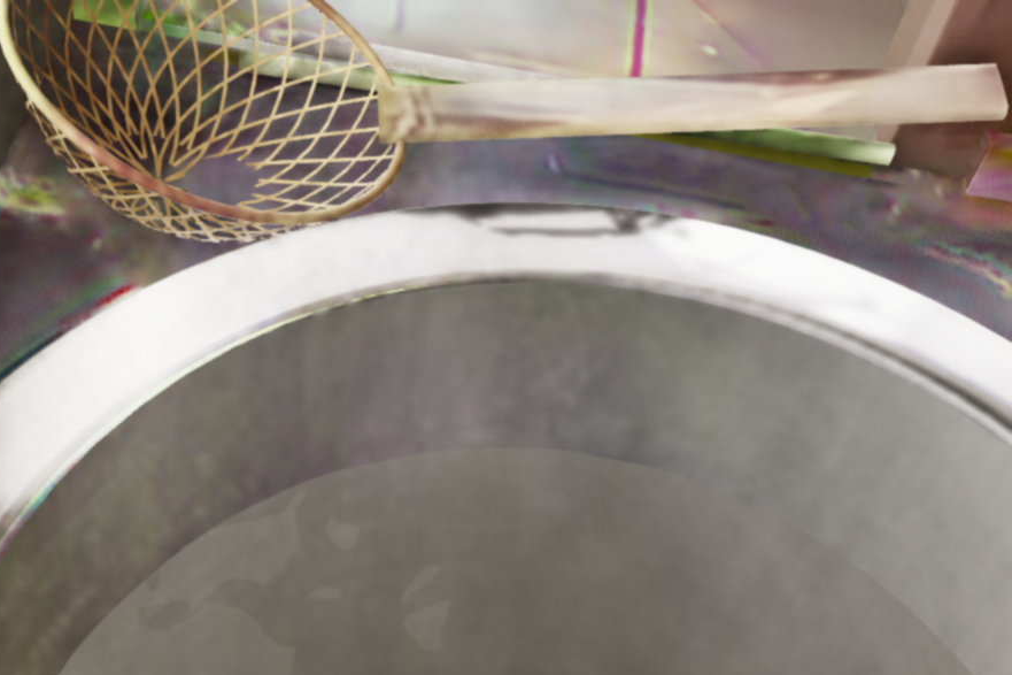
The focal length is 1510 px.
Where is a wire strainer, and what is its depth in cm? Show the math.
Location: (644, 109)
Opposite edges: (35, 121), (963, 121)
Size in the image = 963 − 35 = 928 px
True size ≈ 28.9 cm
Distance = focal length × true size / size in the image = 1510 × 28.9 / 928 = 47.0 cm
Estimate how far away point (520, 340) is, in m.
0.509
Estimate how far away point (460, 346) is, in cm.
50.8
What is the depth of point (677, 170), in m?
0.530
